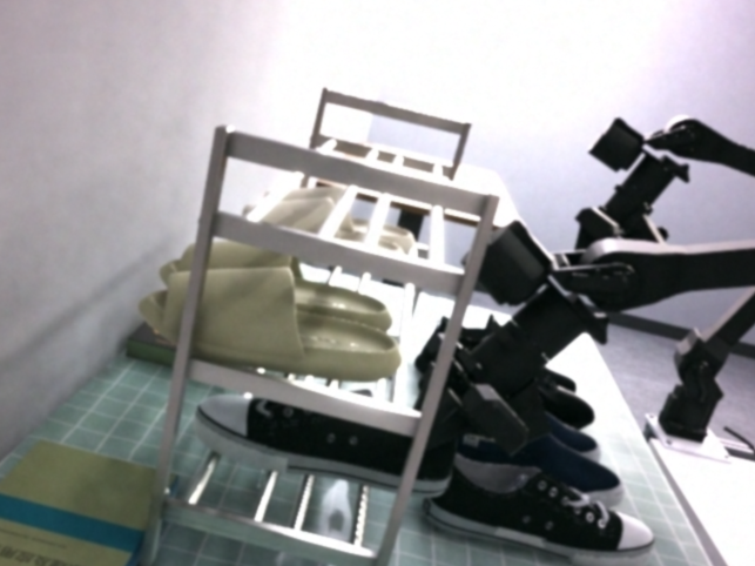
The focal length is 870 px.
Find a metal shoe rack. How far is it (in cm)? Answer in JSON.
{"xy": [167, 511], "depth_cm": 78.4}
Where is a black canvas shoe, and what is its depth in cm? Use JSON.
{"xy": [521, 514], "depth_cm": 96.2}
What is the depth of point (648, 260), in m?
0.774
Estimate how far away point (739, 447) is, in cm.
147.4
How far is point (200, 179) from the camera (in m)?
1.453
